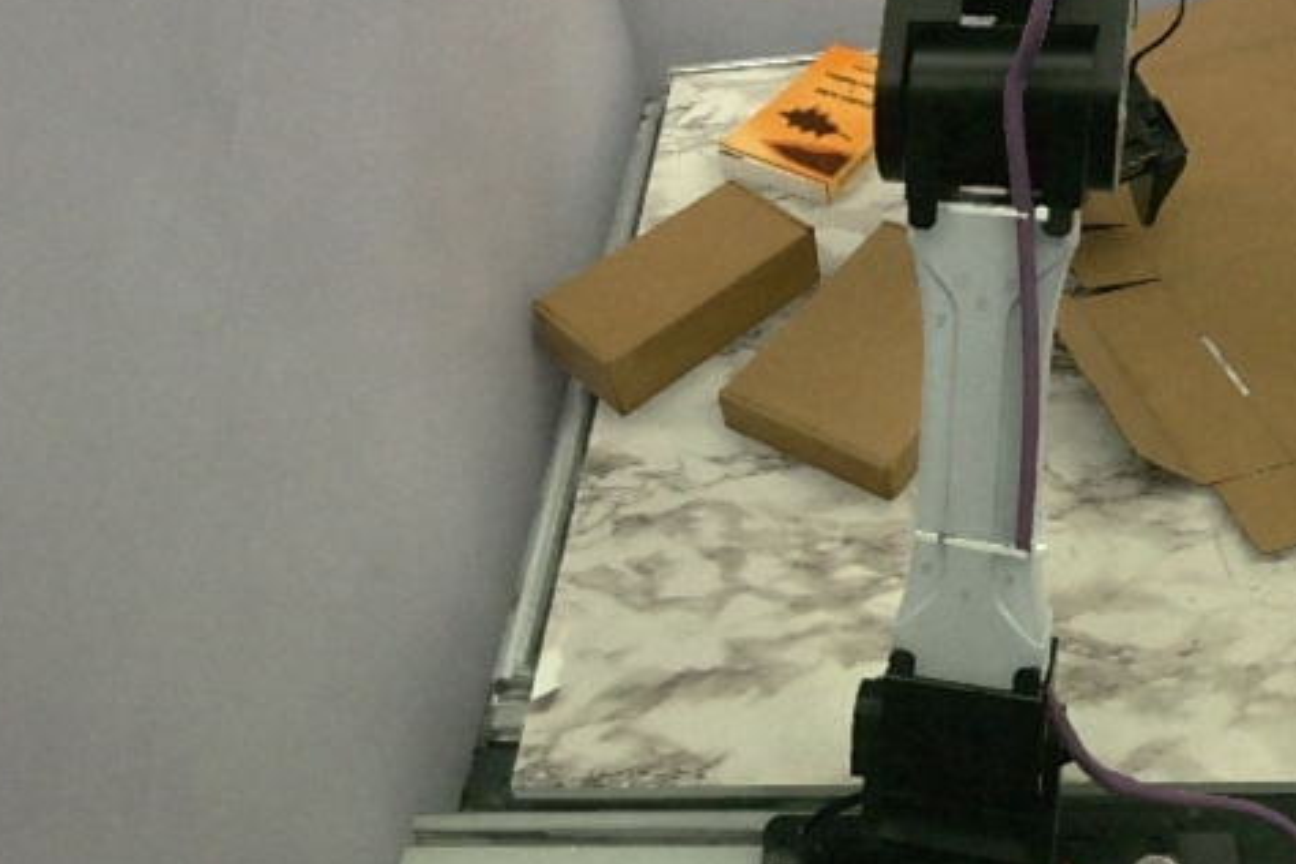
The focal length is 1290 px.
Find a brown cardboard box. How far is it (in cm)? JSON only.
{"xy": [682, 318], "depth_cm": 87.3}
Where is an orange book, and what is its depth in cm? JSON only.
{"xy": [810, 143], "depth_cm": 105.1}
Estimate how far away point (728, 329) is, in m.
0.911
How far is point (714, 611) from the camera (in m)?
0.757
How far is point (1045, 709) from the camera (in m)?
0.509
